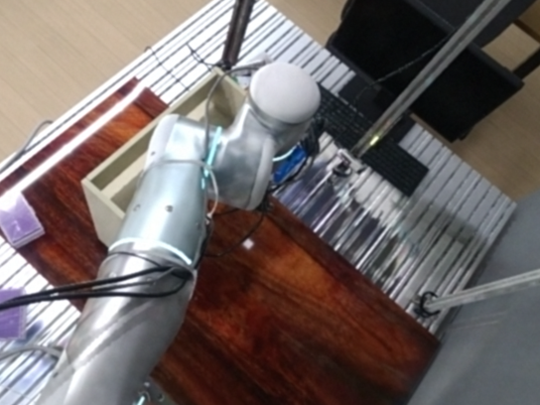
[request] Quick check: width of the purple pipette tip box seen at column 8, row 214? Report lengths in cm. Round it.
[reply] 9
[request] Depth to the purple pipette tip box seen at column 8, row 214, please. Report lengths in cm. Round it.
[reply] 121
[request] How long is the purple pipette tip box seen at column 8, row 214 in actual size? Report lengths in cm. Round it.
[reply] 13
